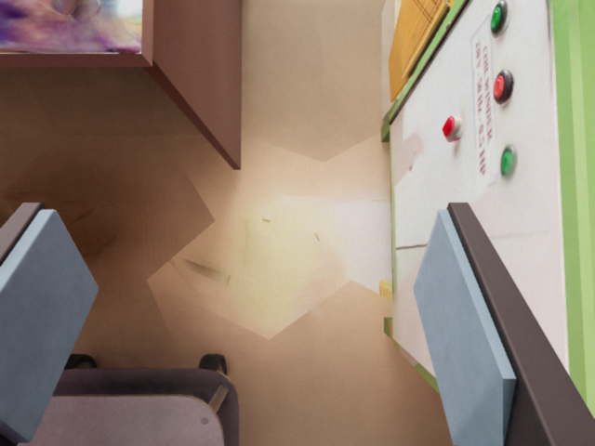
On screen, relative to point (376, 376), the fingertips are higher.
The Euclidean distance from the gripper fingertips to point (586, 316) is 30.6 centimetres.
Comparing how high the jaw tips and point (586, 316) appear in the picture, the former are higher.
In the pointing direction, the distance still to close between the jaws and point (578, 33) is 25.8 centimetres.
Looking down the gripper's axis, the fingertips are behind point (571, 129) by 20.9 centimetres.
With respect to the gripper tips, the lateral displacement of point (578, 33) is 22.6 centimetres right.
